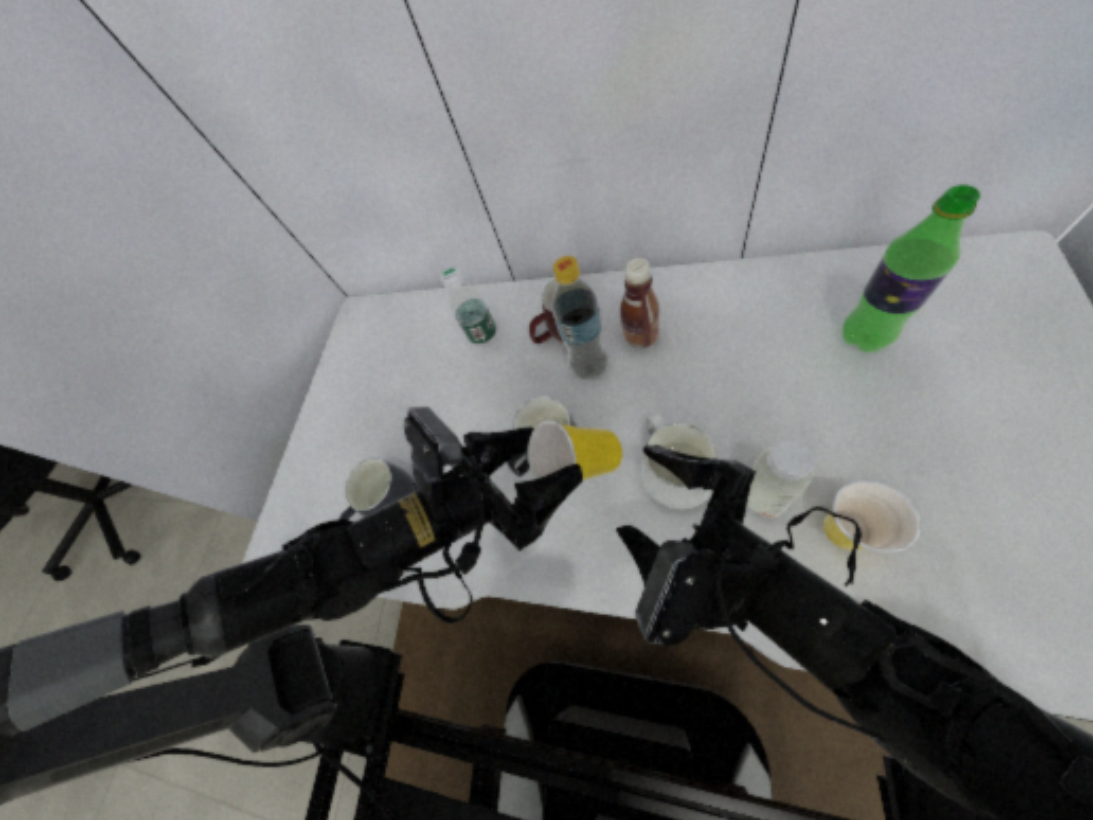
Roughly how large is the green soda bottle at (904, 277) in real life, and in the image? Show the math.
Real size: about 22.1 cm
Opposite edges: (851, 345), (975, 188)
Apparent size = sqrt((975 - 851)^2 + (345 - 188)^2) = 200 px
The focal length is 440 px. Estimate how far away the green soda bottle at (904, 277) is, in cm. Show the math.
Distance = focal length * real size / apparent size = 440 * 22.1 / 200 = 48.6 cm
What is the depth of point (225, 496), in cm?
81.8
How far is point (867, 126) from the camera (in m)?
0.54
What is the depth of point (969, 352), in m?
0.58
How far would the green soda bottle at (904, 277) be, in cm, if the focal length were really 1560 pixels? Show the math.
Distance = focal length * real size / apparent size = 1560 * 22.1 / 200 = 172.4 cm
